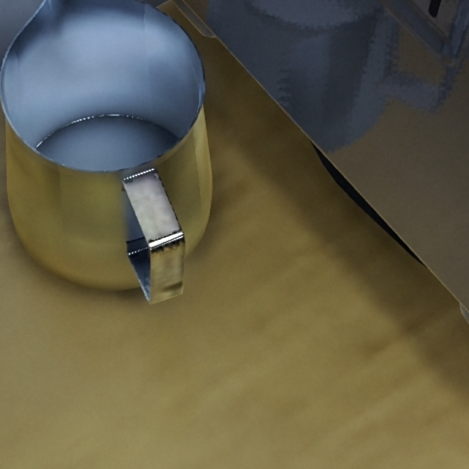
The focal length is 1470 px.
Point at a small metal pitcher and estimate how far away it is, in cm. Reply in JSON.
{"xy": [122, 206], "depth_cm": 48.9}
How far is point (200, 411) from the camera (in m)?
0.53
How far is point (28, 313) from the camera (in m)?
0.54
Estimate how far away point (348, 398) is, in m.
0.53
